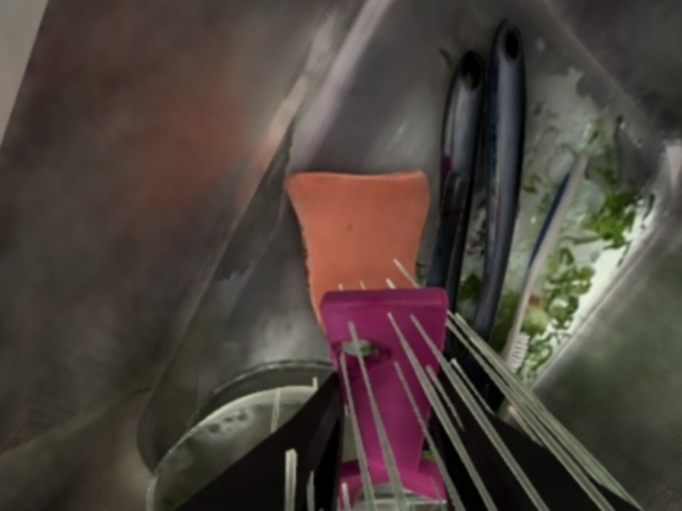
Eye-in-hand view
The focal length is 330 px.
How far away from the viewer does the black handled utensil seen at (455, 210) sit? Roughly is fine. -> That's 21 cm.
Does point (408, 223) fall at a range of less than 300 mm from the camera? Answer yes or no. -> Yes
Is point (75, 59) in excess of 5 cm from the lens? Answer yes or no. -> Yes
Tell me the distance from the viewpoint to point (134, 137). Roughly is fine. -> Close to 11 cm.
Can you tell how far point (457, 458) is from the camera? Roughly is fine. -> 8 cm from the camera.
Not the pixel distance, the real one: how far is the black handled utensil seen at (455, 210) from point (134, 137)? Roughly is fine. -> Somewhere around 16 cm.
